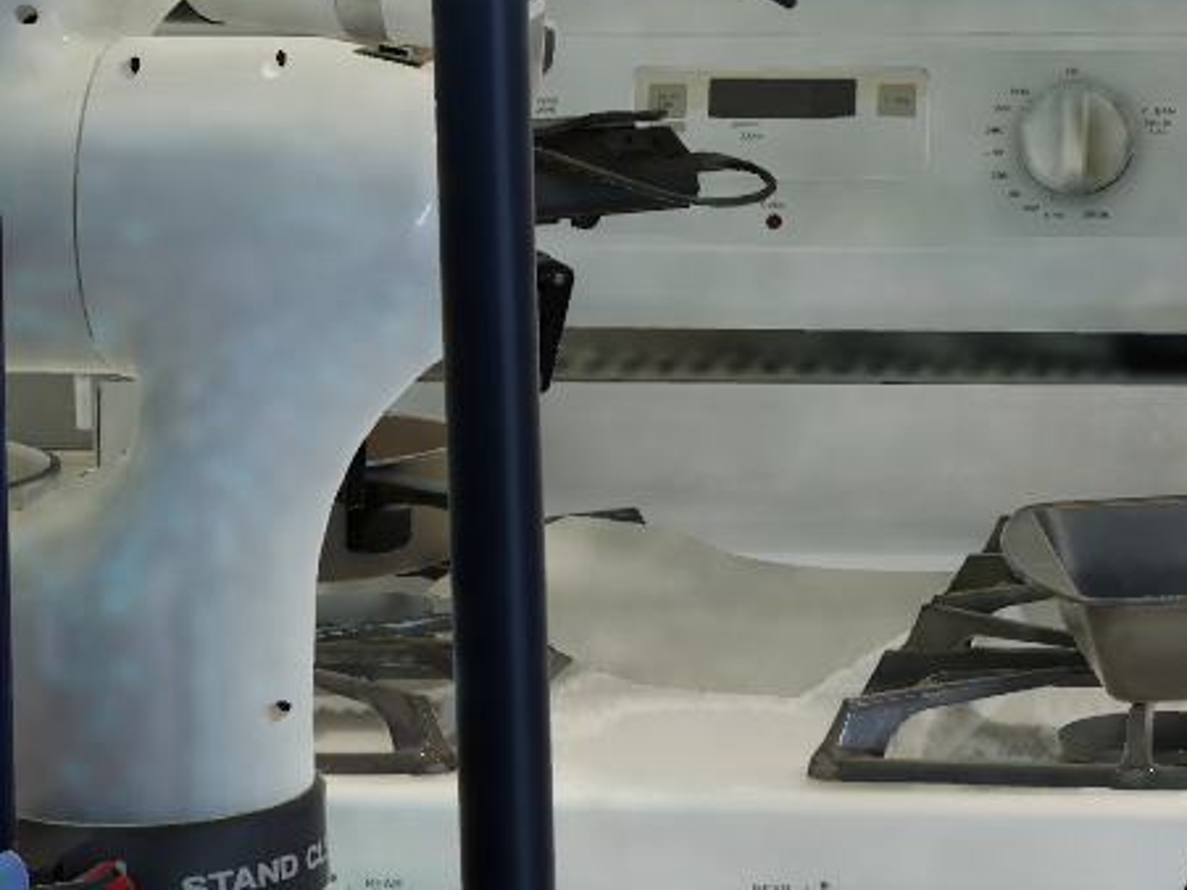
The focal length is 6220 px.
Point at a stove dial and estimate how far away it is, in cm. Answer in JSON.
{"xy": [1067, 140], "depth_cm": 289.1}
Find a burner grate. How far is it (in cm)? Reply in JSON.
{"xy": [854, 735], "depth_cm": 247.9}
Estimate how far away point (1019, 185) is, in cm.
291.4
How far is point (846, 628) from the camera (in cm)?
277.7
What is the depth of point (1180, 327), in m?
2.898
